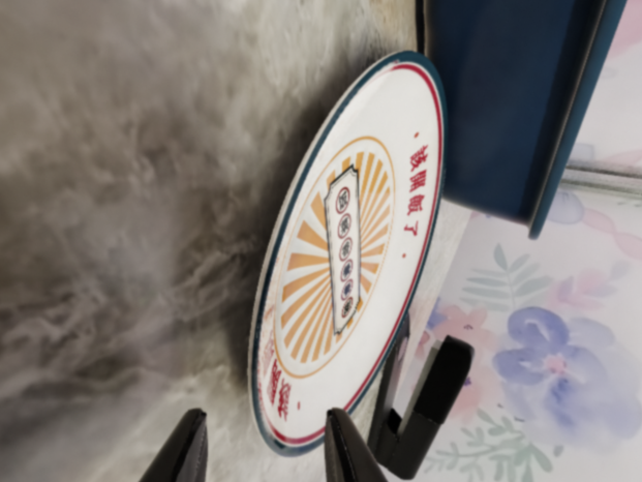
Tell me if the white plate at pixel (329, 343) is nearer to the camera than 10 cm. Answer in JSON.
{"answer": false}
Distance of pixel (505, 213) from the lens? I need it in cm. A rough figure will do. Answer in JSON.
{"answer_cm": 23}
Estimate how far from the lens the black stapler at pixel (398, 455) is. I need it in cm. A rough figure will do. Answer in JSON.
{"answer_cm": 34}
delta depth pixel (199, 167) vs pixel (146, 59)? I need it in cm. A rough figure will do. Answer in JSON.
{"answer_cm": 2}
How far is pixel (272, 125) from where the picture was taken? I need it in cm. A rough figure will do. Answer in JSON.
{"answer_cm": 11}
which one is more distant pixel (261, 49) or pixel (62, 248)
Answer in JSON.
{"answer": "pixel (261, 49)"}
